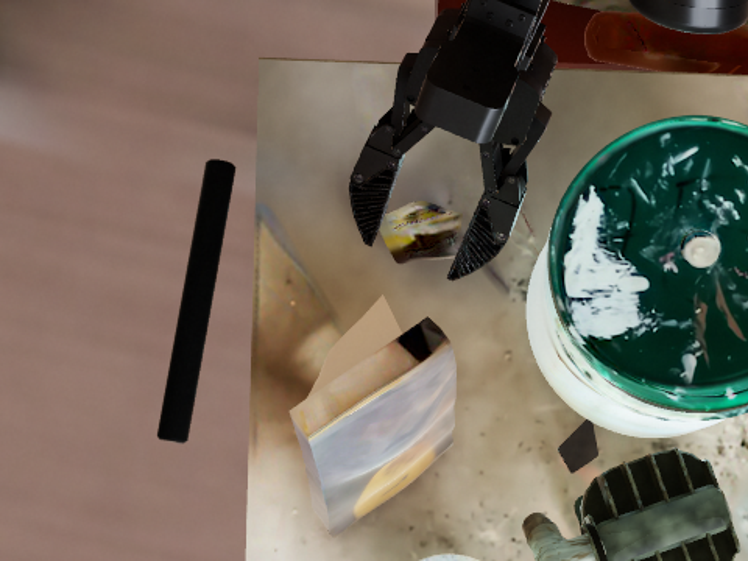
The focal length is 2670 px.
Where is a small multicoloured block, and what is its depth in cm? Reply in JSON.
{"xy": [402, 239], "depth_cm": 171.9}
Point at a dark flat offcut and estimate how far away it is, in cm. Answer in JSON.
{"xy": [582, 448], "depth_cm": 184.8}
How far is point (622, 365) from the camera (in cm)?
163.4
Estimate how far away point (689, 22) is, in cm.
154.5
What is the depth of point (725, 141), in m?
1.66
